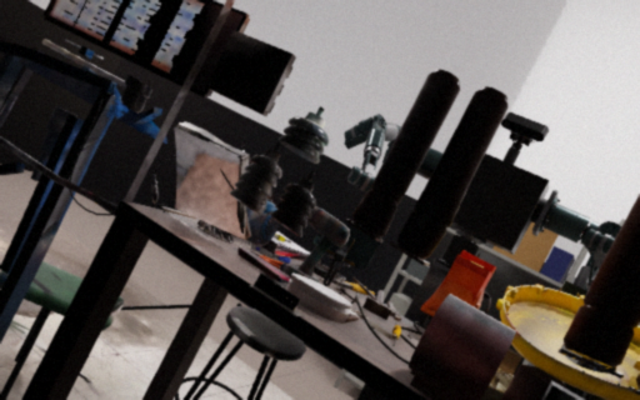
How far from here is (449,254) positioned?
189.9cm

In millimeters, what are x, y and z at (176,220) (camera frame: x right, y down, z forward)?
(-335, 48, 1267)

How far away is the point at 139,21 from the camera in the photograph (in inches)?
50.77

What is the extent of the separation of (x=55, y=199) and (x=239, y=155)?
23.96 inches

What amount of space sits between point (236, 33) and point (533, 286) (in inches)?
32.36

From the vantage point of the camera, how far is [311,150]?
1047 millimetres

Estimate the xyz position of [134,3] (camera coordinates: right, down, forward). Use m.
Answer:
(-0.448, -0.475, 1.306)

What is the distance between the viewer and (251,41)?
3.683 feet

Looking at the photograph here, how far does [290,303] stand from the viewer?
0.989 meters

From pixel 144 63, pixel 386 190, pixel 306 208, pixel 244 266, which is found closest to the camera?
pixel 386 190

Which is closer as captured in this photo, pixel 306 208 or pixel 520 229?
pixel 306 208

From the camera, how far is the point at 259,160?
105.8 cm

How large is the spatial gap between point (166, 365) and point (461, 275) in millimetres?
885

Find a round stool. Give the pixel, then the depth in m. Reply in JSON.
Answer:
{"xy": [253, 324], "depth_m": 1.897}

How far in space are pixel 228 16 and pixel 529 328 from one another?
0.897 metres

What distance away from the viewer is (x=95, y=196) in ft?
4.054

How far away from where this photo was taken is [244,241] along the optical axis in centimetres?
145.9

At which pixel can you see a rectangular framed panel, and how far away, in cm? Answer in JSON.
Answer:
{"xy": [228, 214], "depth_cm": 120.0}

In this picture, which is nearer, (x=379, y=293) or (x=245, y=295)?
(x=245, y=295)
